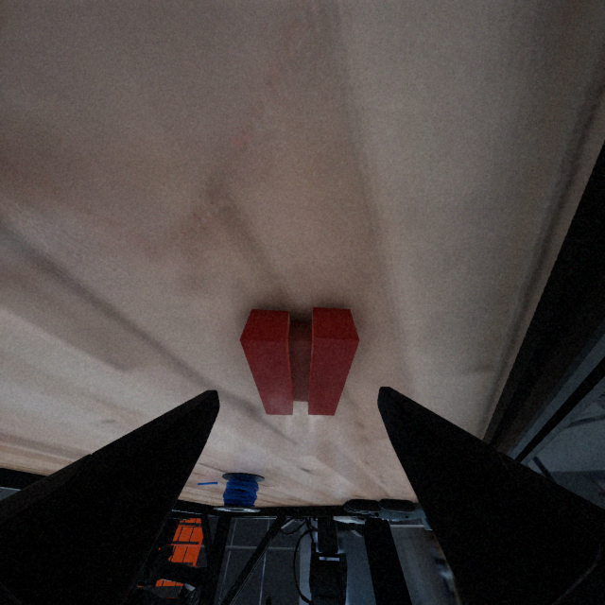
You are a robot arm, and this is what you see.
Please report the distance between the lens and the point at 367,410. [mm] ~141 mm.
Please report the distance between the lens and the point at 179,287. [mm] ~75 mm.
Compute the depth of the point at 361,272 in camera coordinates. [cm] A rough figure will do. ~7 cm.
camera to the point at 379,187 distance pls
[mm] ~52 mm.
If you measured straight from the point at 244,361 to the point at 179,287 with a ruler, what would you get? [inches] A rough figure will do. ~2 in.
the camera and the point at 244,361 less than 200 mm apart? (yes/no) Yes.
